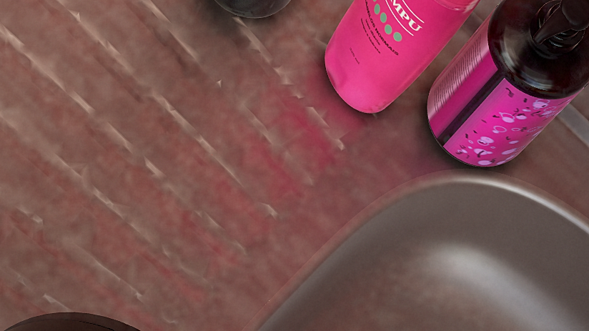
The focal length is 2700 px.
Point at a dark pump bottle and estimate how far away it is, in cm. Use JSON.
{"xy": [465, 101], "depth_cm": 164.1}
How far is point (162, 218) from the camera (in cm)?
164.7
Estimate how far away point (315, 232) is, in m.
1.669
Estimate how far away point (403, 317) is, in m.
1.783
